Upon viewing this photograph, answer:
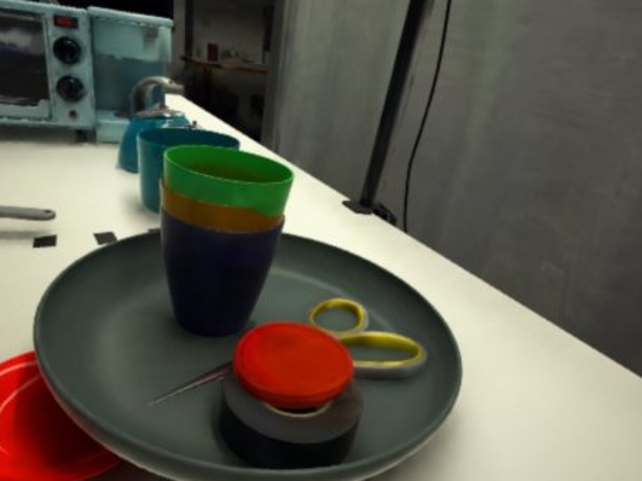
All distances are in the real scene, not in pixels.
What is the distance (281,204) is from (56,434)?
0.531 feet

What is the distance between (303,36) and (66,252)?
1.491 meters

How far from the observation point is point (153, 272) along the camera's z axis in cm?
33.1

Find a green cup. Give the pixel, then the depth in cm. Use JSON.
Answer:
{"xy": [251, 171], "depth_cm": 29.8}

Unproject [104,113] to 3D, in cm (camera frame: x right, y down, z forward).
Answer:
(-38.4, -22.6, 77.2)

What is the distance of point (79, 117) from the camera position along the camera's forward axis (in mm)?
697

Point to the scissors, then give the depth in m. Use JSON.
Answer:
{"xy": [377, 339], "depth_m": 0.306}

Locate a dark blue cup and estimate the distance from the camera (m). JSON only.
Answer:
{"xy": [202, 272], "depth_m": 0.250}

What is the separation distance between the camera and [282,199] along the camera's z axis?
254mm

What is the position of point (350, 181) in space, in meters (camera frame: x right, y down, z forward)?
(0.098, -0.193, 1.429)

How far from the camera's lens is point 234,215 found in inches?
9.30

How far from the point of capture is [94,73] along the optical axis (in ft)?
2.513

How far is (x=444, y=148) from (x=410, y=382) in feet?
2.869

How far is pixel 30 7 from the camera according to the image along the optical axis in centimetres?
61.8

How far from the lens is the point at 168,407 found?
22.1 centimetres

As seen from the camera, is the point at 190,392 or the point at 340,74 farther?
the point at 340,74

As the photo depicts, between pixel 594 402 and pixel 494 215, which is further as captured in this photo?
pixel 494 215

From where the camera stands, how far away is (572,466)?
0.796ft

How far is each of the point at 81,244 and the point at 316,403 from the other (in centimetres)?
30.0
